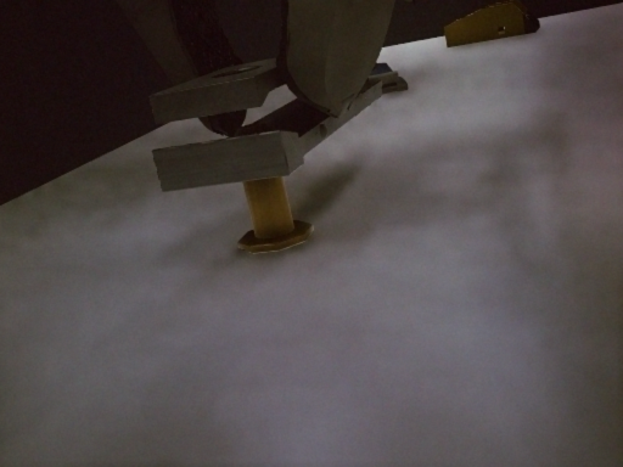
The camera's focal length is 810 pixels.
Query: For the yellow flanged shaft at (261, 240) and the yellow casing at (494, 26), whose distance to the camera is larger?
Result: The yellow casing
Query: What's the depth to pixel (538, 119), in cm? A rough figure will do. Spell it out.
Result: Twenty-eight centimetres
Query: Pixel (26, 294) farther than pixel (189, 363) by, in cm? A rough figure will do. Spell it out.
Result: Six centimetres
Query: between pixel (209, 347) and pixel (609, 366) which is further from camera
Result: Pixel (209, 347)
